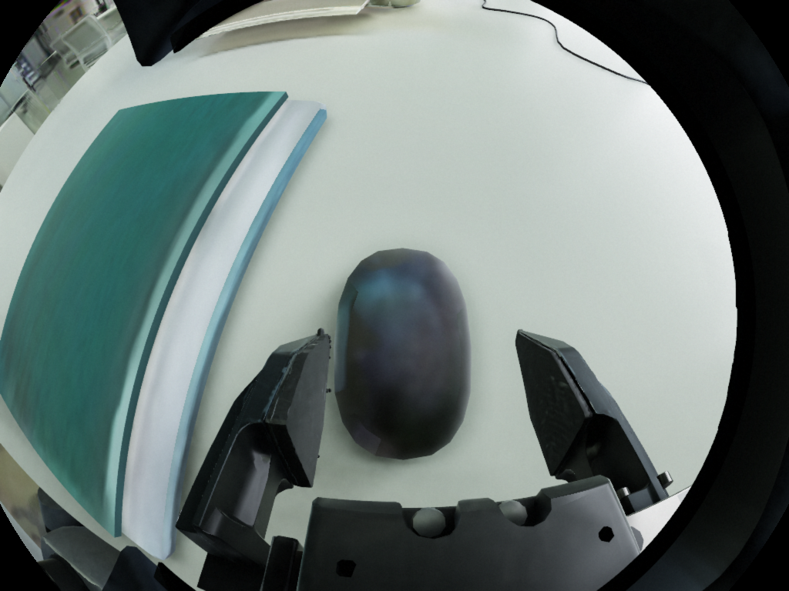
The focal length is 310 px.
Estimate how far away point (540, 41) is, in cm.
29.4
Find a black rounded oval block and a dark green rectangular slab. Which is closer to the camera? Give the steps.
Black rounded oval block: pixel (404, 394), depth ≈ 11.2 cm
Dark green rectangular slab: pixel (112, 320), depth ≈ 13.2 cm
Compare the depths: 11.2 < 13.2
Closer: black rounded oval block
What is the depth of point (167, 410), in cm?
12.5
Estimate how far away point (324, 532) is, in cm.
2.3
